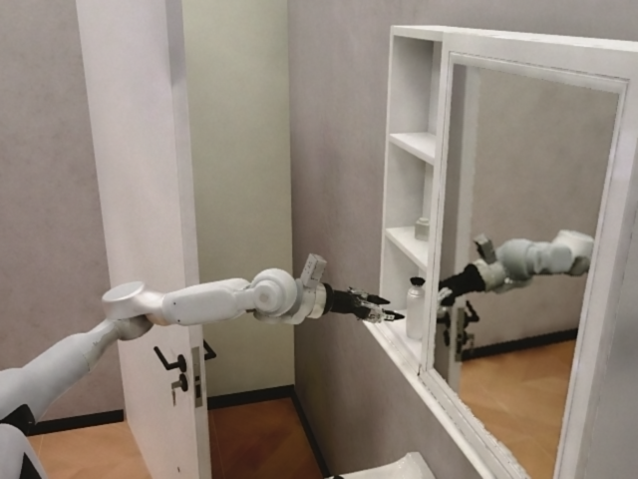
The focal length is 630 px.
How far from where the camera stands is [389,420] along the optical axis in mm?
1905

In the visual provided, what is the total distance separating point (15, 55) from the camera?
2464 mm

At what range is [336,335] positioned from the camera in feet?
7.866

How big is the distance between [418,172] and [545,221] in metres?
0.611

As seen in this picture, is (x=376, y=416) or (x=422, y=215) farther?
(x=376, y=416)

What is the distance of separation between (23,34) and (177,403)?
155.8 cm

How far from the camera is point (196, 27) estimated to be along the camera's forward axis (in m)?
2.571

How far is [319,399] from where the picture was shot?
278.0 centimetres

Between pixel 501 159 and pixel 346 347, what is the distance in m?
1.451

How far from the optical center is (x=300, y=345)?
10.036 feet

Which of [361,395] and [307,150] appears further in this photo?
[307,150]

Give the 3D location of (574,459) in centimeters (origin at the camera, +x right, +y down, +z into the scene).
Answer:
(33.7, 29.0, 82.7)

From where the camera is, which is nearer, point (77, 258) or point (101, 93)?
point (101, 93)

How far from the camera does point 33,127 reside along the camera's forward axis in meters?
2.570

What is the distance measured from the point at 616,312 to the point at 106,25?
1.831 meters

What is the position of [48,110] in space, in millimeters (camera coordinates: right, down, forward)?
(-1108, -528, 2563)

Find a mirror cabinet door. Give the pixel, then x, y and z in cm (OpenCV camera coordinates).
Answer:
(509,340), at (29.5, 15.6, 96.7)

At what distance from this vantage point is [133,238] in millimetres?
2216
